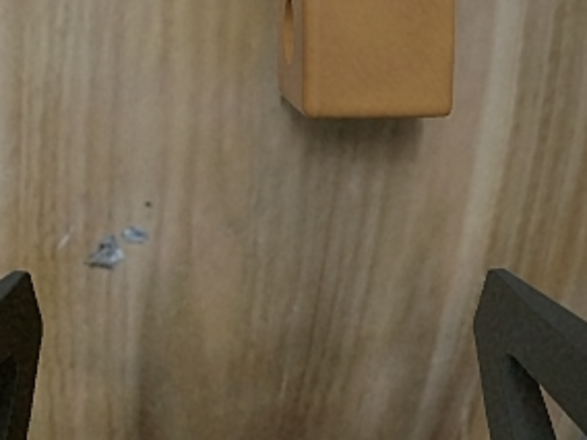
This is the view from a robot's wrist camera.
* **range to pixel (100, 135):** 21.5 cm
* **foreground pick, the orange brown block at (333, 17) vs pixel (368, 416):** The orange brown block at (333, 17)
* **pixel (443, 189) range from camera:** 24.0 cm
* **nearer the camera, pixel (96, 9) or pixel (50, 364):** Pixel (96, 9)
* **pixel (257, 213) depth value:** 23.2 cm
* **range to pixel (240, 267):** 23.7 cm
